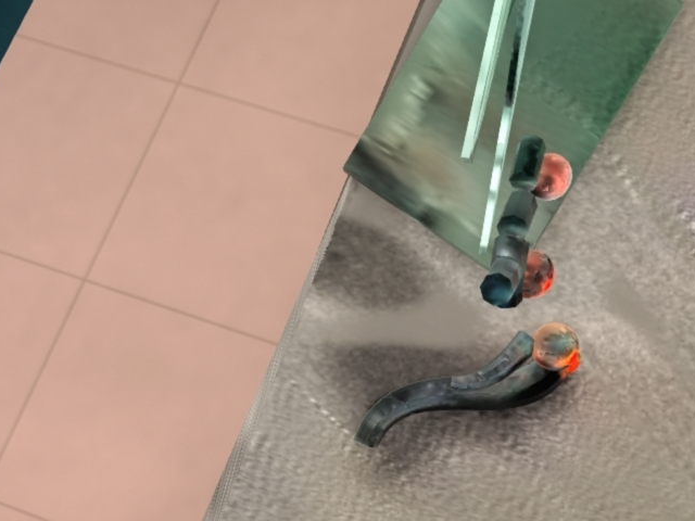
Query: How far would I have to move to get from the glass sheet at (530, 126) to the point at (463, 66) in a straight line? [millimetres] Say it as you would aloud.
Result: Seventy-two millimetres
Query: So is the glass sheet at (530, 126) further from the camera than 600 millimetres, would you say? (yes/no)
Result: Yes
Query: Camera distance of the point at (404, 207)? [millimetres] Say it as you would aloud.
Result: One thousand one hundred sixty-seven millimetres
